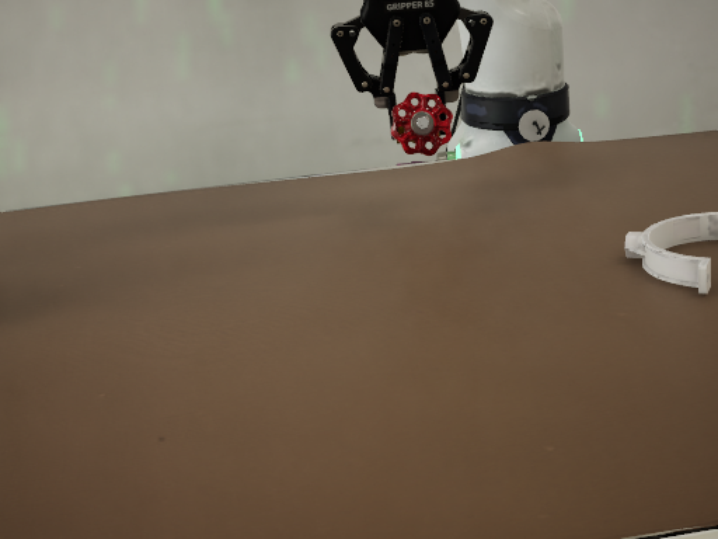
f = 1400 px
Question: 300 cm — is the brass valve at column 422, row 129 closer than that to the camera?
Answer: yes

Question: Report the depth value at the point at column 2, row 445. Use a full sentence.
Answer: The point at column 2, row 445 sits 82.3 cm from the camera.

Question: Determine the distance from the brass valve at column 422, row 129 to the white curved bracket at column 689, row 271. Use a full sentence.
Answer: The distance separating the brass valve at column 422, row 129 and the white curved bracket at column 689, row 271 is roughly 28.0 cm.

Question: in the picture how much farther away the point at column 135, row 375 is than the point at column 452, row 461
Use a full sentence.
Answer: Along the optical axis, the point at column 135, row 375 is offset behind the point at column 452, row 461 by 16.1 cm.

